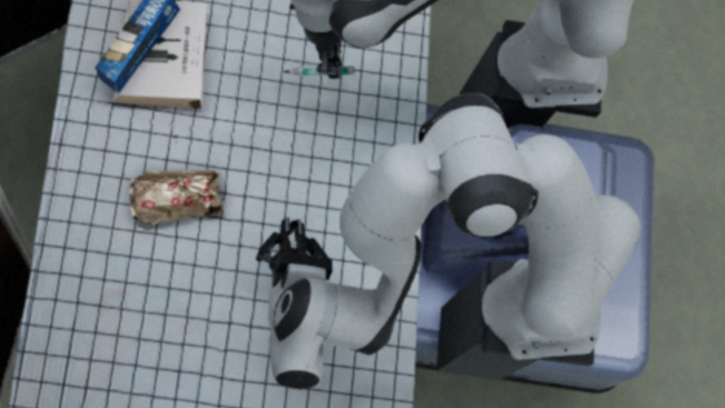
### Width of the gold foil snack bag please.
About 0.1 m.

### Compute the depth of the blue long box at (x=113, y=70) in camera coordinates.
About 2.0 m.

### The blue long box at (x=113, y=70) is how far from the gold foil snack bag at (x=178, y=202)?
About 0.3 m.

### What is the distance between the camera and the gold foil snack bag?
About 2.0 m.

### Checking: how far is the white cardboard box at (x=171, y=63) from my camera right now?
About 2.1 m.

